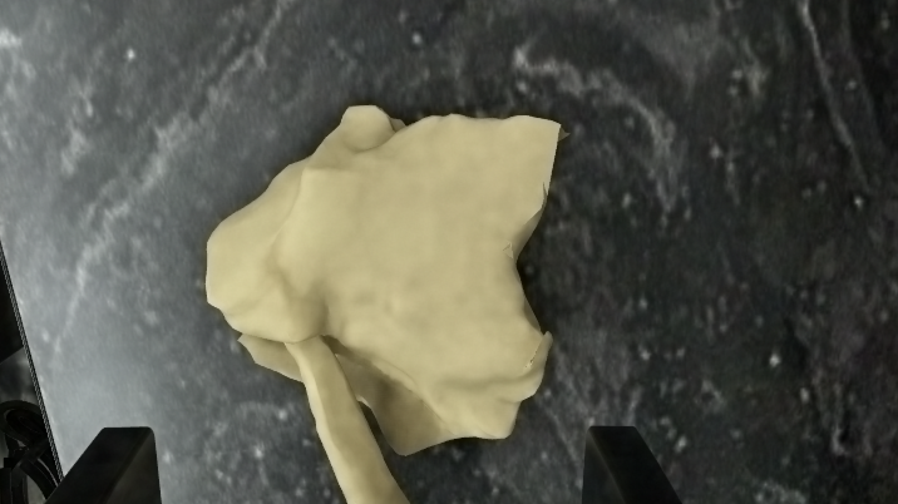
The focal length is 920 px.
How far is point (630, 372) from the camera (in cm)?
21.2
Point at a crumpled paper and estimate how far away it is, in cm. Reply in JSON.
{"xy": [399, 330], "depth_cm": 17.1}
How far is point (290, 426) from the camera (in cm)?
21.8
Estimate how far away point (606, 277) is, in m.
0.205
